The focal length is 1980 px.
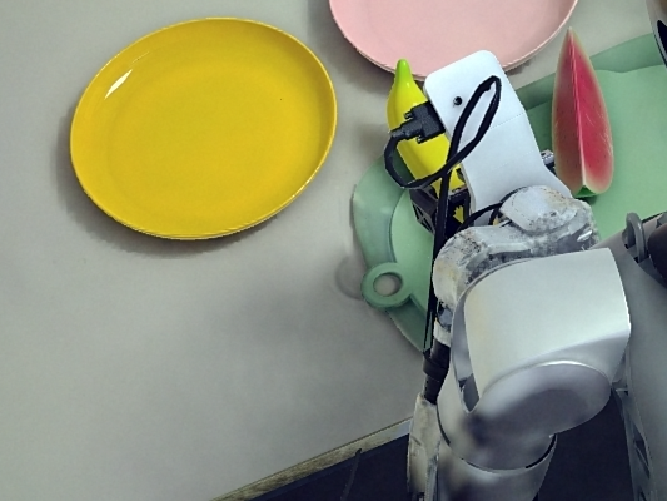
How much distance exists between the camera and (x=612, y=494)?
210.1 centimetres

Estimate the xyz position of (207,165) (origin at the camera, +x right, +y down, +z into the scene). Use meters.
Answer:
(-0.092, -0.062, 1.446)

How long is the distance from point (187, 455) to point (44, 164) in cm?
27.7

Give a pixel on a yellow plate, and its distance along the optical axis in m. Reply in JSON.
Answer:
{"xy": [229, 133], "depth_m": 1.459}

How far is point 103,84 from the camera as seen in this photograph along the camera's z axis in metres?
1.488

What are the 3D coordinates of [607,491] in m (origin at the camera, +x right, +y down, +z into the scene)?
(0.292, 0.256, 2.104)

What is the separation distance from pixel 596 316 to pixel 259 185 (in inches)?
18.70

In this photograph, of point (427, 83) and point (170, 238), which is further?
point (170, 238)

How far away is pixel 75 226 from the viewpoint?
1441 mm

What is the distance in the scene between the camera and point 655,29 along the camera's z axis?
0.977 metres

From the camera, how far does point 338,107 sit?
1466 millimetres

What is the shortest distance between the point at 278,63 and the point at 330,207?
13.5 centimetres

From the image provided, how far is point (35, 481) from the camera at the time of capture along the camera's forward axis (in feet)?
4.364

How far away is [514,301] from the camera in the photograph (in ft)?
3.347

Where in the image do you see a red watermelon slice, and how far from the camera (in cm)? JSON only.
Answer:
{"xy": [577, 139], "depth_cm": 134.4}

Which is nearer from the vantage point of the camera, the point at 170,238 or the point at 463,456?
the point at 463,456

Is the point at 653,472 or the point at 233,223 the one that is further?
the point at 233,223

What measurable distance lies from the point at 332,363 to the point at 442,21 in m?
0.299

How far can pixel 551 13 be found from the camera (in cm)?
147.9
